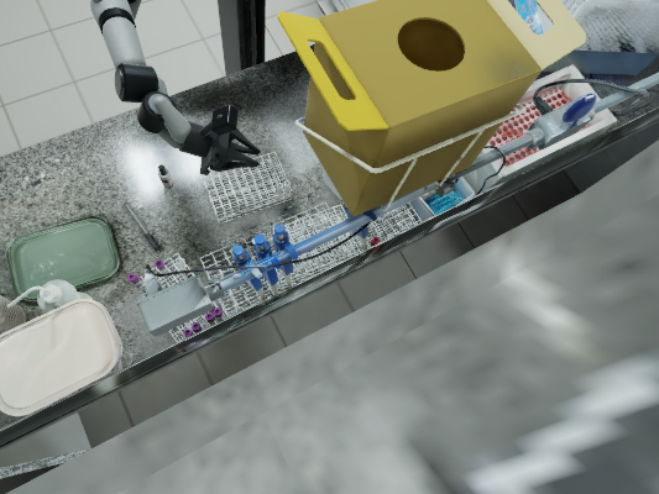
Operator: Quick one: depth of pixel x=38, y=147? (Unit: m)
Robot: ~1.086 m
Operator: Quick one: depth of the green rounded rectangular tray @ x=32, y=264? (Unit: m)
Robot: ~0.996 m
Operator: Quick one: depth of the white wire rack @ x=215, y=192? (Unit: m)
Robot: ~1.102 m
